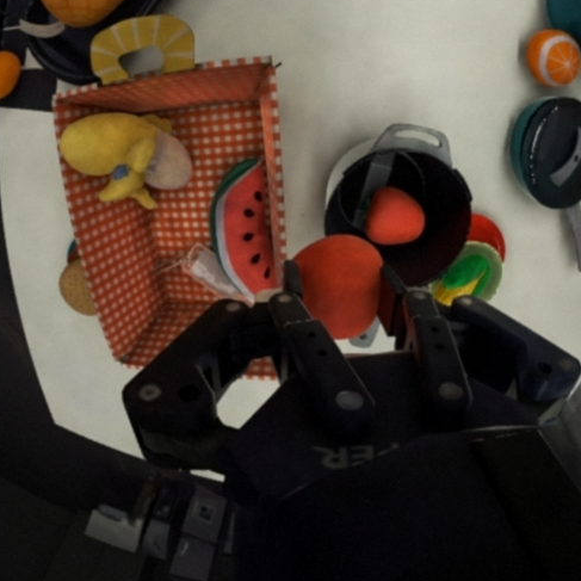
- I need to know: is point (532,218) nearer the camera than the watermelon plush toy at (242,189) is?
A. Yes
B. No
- B
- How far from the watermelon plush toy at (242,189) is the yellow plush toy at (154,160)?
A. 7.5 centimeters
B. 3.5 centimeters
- A
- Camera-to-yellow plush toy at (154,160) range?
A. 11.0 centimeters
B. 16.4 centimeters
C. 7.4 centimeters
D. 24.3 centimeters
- D
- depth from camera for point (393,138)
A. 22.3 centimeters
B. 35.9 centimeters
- A
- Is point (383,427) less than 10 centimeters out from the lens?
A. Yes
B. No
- A
